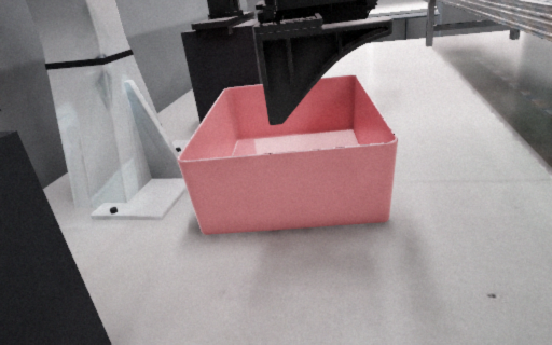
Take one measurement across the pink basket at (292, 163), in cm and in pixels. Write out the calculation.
Real span: about 23.0 cm
Edge pixels: (177, 162), (397, 146)
Span in the image = sqrt((397 - 177)^2 + (162 - 146)^2) = 221 px
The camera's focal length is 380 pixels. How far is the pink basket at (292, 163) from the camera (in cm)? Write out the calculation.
Distance = focal length * real span / span in the image = 380 * 23.0 / 221 = 39.5 cm
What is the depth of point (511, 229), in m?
0.399
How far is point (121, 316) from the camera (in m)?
0.352
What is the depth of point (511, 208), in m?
0.431
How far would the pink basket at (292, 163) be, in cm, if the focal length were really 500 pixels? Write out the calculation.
Distance = focal length * real span / span in the image = 500 * 23.0 / 221 = 52.0 cm
